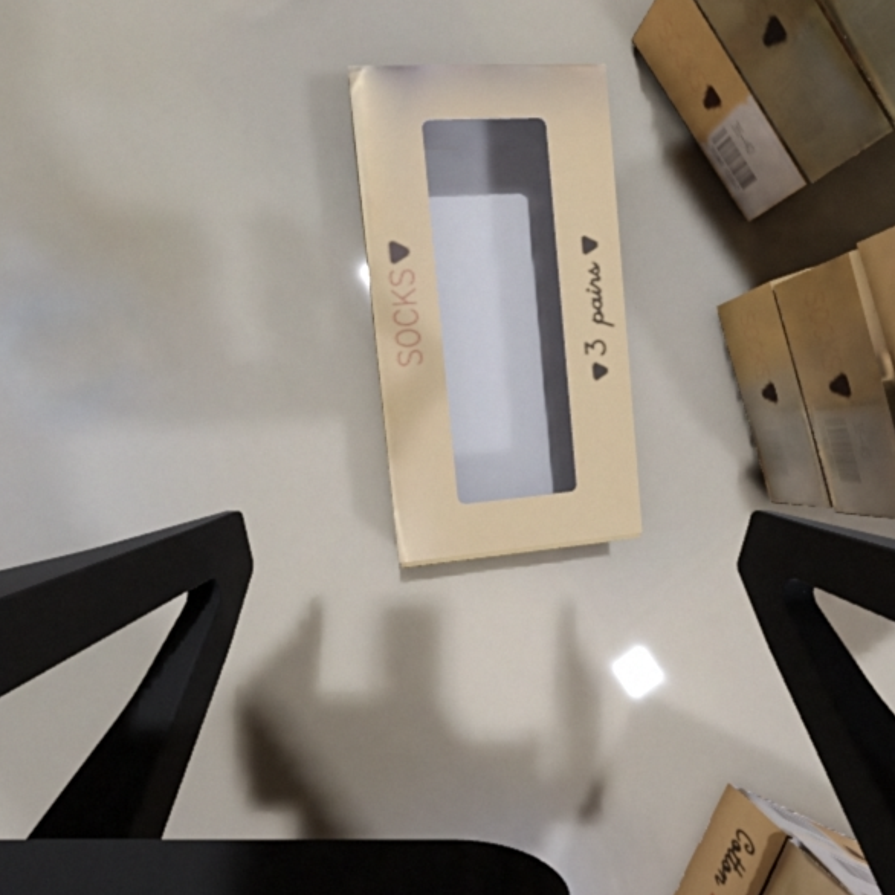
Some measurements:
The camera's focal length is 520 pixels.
Q1. Are my fingertips within 0.4 m of pixel (170,306)? (Y/N)
A1. Y.

Q2. how far forward must the claw go to be level with pixel (648,95)
A2. Roughly 0.198 m.

Q3. Robot, how far up or down in your own frame do you need to shift to line up with pixel (648,95)?
A3. Up by 0.103 m.

Q4. Looking at the image, is pixel (648,95) situated on the gripper's left or right?
A4. Right.

